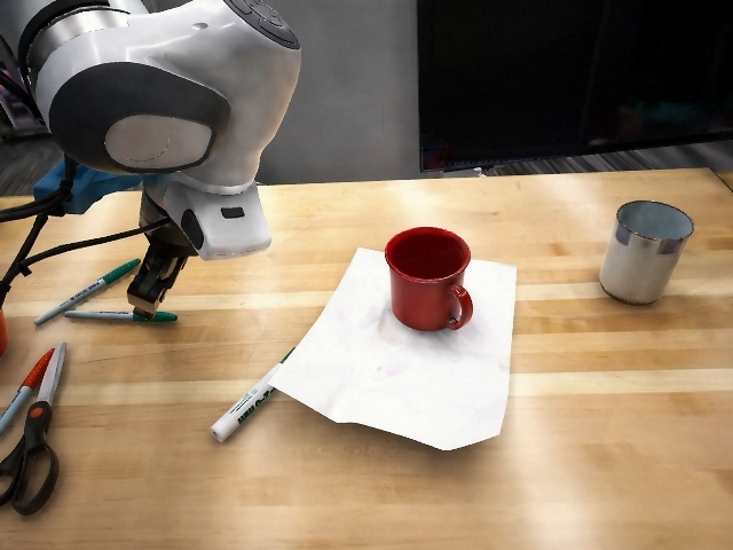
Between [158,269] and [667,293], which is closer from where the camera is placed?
[158,269]

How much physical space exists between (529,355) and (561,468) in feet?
0.41

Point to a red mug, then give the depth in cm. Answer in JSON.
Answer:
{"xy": [415, 301], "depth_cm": 53.5}

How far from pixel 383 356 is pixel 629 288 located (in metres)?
0.28

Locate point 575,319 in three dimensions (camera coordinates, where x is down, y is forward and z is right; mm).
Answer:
(49, 570, 230)

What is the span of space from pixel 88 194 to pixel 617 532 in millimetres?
492

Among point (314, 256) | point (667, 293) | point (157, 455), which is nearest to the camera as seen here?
point (157, 455)

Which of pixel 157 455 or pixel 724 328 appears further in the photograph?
pixel 724 328

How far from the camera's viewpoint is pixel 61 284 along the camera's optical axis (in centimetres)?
66.6

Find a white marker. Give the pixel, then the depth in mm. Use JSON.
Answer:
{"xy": [223, 429], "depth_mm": 471}

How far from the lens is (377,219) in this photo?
2.417ft

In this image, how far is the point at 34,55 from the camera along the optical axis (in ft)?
1.03

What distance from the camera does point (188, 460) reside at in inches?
18.38

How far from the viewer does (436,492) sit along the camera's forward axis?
0.43m

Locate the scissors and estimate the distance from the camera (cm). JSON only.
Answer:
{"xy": [39, 427], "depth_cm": 48.4}

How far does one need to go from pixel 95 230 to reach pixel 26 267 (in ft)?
1.39

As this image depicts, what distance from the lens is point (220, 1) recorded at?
1.117ft

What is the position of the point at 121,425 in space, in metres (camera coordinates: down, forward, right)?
(0.145, 0.499, -0.236)

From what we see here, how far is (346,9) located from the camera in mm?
1533

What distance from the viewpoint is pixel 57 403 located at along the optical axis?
1.715 feet
